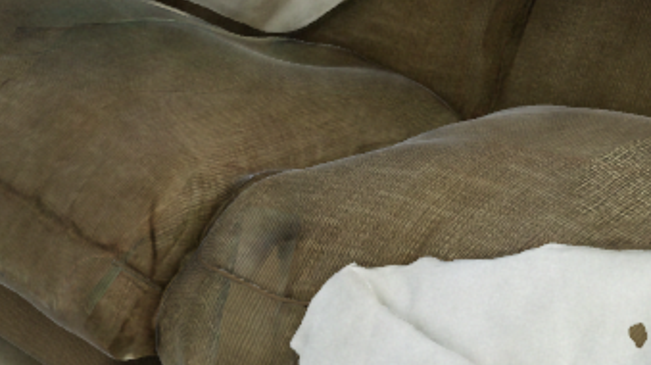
What's the range from the camera to the couch near [131, 139]? 1.079m
How far does the white cloth near [446, 356] lie from the point of view of this shot? 0.797m
Guess how far the spot at pixel [267, 185] is from the lens. 1.004m
